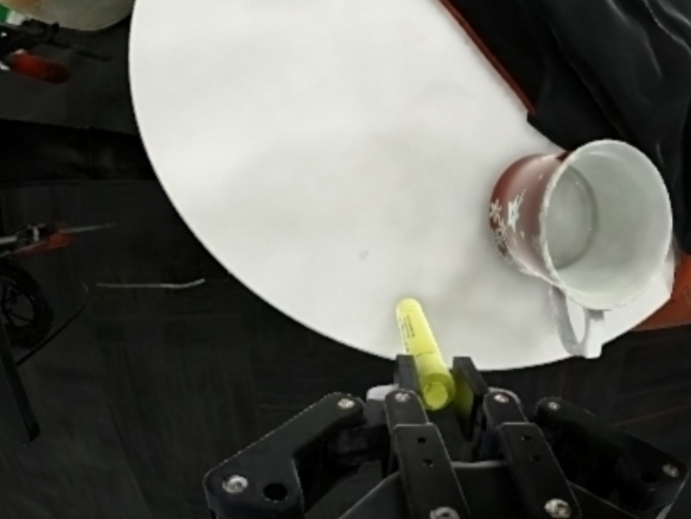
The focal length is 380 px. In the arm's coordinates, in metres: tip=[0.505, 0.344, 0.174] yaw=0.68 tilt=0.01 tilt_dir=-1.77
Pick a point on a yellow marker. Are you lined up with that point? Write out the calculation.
Yellow marker: at (409, 316)
Going straight down, the gripper lands at: (411, 312)
Offset right in the image ~ -0.004 m
Offset up in the image ~ 0.007 m
Image right, in the arm's axes = (cos(yaw), sin(yaw)) = (cos(0.68), sin(0.68)) = (0.778, 0.629)
Image up, in the arm's axes = (-sin(yaw), cos(yaw)) = (-0.629, 0.778)
Move = offset right * image right + offset up * image up = -0.004 * (0.778, 0.629) + 0.007 * (-0.629, 0.778) = (-0.008, 0.003) m
Goal = tip + move = (0.505, 0.344) + (-0.008, 0.003) = (0.497, 0.347) m
Distance to move = sqrt((-0.008)**2 + 0.003**2) = 0.009 m
Lined up (within 0.02 m)? 0.009 < 0.02, so yes
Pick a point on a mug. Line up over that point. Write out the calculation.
Mug: at (576, 244)
Going straight down, the gripper lands at: (411, 312)
Offset right in the image ~ 0.126 m
Offset up in the image ~ 0.056 m
Image right, in the arm's axes = (cos(yaw), sin(yaw)) = (cos(0.68), sin(0.68)) = (0.778, 0.629)
Image up, in the arm's axes = (-sin(yaw), cos(yaw)) = (-0.629, 0.778)
Move = offset right * image right + offset up * image up = 0.126 * (0.778, 0.629) + 0.056 * (-0.629, 0.778) = (0.063, 0.123) m
Goal = tip + move = (0.505, 0.344) + (0.063, 0.123) = (0.568, 0.467) m
Distance to move = sqrt(0.063**2 + 0.123**2) = 0.138 m
Lined up to begin with (within 0.02 m)? 0.138 >= 0.02, so no
